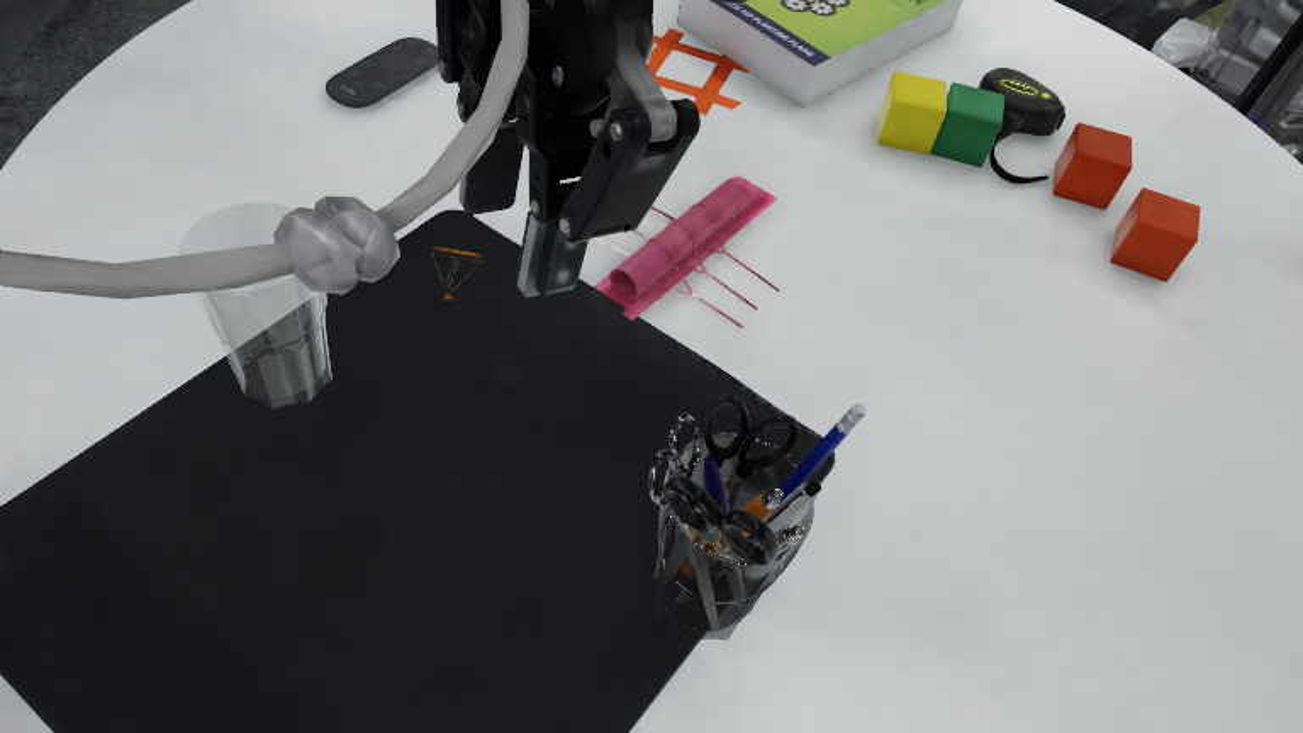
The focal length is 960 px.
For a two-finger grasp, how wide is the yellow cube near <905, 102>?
6.1 centimeters.

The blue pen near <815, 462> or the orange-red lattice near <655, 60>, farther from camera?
The orange-red lattice.

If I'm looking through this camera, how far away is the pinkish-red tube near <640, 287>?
71.9 centimeters.

